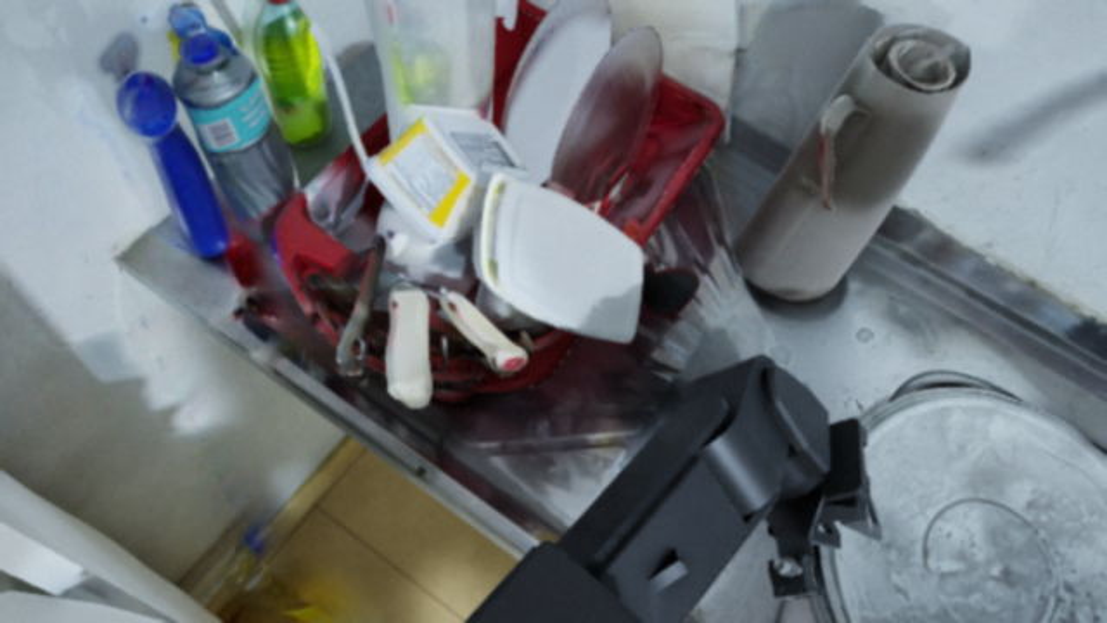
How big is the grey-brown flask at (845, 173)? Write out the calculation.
Physical size: about 28.8 cm
Opposite edges: (767, 292), (941, 31)
Size in the image = sqrt((941 - 767)^2 + (292 - 31)^2) = 314 px
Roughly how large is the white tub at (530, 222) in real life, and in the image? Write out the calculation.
Physical size: about 14.8 cm
Opposite edges: (474, 229), (641, 290)
Size in the image = sqrt((641 - 474)^2 + (290 - 229)^2) = 178 px
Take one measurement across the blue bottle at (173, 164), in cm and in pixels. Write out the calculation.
Physical size: about 4.0 cm
Opposite edges: (156, 173), (198, 152)
Size in the image = sqrt((198 - 156)^2 + (173 - 152)^2) = 47 px
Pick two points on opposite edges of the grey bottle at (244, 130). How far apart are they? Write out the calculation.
Physical size: about 6.7 cm
Opposite edges: (202, 151), (274, 117)
Size in the image = sqrt((274 - 202)^2 + (151 - 117)^2) = 80 px
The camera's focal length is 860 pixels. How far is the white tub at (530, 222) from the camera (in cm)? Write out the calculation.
Distance from the camera = focal length * physical size / size in the image = 860 * 14.8 / 178 = 71.5 cm
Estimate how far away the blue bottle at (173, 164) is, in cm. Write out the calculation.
Distance from the camera = focal length * physical size / size in the image = 860 * 4.0 / 47 = 73.2 cm
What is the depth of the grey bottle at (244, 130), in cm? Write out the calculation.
Distance from the camera = focal length * physical size / size in the image = 860 * 6.7 / 80 = 72.0 cm
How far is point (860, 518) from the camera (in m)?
0.615
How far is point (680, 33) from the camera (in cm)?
86.8
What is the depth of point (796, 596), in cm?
57.4
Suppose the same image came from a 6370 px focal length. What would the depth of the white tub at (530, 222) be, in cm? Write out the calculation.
Distance from the camera = focal length * physical size / size in the image = 6370 * 14.8 / 178 = 529.6 cm
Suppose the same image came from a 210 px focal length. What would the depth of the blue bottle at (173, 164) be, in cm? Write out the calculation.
Distance from the camera = focal length * physical size / size in the image = 210 * 4.0 / 47 = 17.9 cm
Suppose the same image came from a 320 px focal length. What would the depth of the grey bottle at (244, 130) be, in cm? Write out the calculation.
Distance from the camera = focal length * physical size / size in the image = 320 * 6.7 / 80 = 26.8 cm
